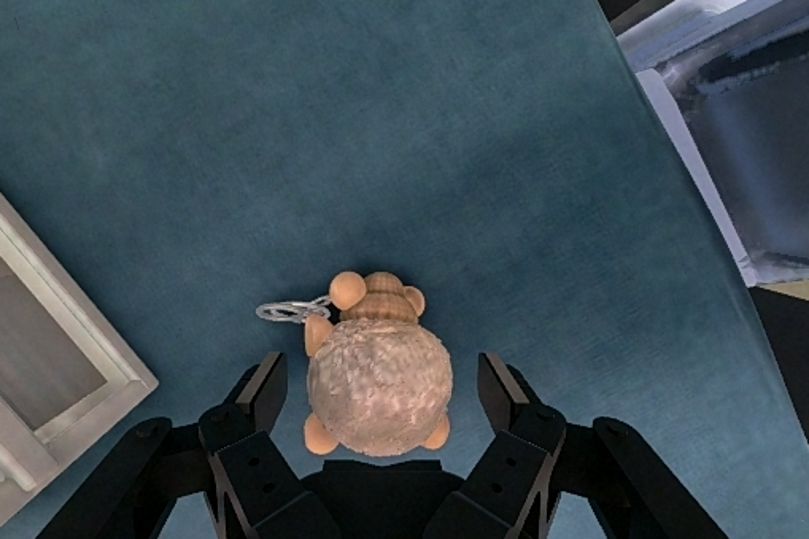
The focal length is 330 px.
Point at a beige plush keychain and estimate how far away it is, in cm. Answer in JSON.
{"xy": [404, 372], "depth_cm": 12.3}
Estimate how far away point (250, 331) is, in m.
0.184
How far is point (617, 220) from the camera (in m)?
0.177
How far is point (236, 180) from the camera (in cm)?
17.4
